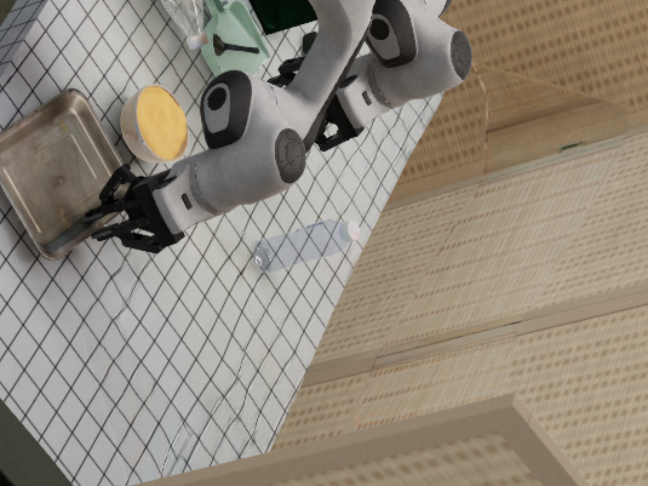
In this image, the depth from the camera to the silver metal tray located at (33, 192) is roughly 3.4 m.
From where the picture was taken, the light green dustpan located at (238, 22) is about 3.9 m away.
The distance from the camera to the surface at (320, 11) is 3.3 m.
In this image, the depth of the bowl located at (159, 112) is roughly 3.6 m.
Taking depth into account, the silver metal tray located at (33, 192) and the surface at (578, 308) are 1.0 m apart.
